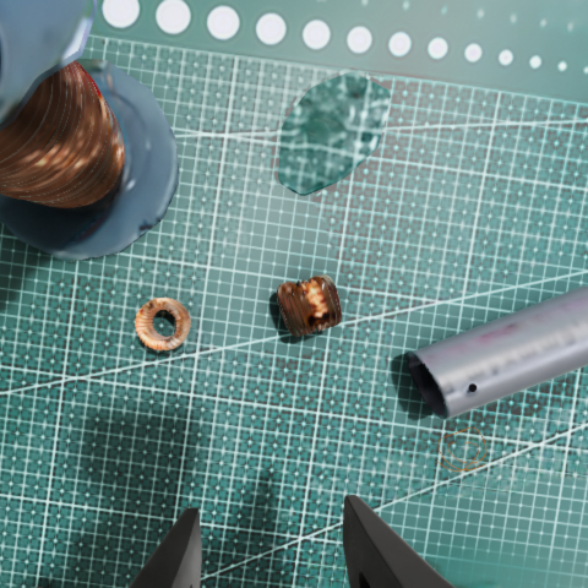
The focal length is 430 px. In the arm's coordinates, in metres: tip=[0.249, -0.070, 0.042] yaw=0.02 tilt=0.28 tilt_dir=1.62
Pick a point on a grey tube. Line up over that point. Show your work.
Grey tube: at (490, 355)
Going straight down, the gripper lands at: (264, 427)
Offset right in the picture ≈ 0.076 m
Offset up in the picture ≈ 0.030 m
Picture right, in the arm's axes = (cos(yaw), sin(yaw)) = (cos(0.02), sin(0.02)) = (1.000, 0.020)
Picture up, in the arm's axes = (-sin(yaw), cos(yaw)) = (-0.020, 1.000)
Move = offset right * picture right + offset up * picture up = 0.076 * (1.000, 0.020) + 0.030 * (-0.020, 1.000) = (0.075, 0.032) m
Target = tip + move = (0.249, -0.070) + (0.075, 0.032) = (0.324, -0.038) m
Distance to move = sqrt(0.075^2 + 0.032^2) = 0.082 m
Already lined up (within 0.02 m)? 0.082 >= 0.02, so no
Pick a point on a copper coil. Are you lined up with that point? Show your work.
Copper coil: at (174, 309)
Going straight down, the gripper lands at: (264, 427)
Offset right in the picture ≈ -0.030 m
Offset up in the picture ≈ 0.048 m
Picture right, in the arm's axes = (cos(yaw), sin(yaw)) = (cos(0.02), sin(0.02)) = (1.000, 0.020)
Picture up, in the arm's axes = (-sin(yaw), cos(yaw)) = (-0.020, 1.000)
Move = offset right * picture right + offset up * picture up = -0.030 * (1.000, 0.020) + 0.048 * (-0.020, 1.000) = (-0.031, 0.047) m
Target = tip + move = (0.249, -0.070) + (-0.031, 0.047) = (0.218, -0.023) m
Distance to move = sqrt((-0.031)^2 + 0.047^2) = 0.056 m
Lined up (within 0.02 m)? 0.056 >= 0.02, so no
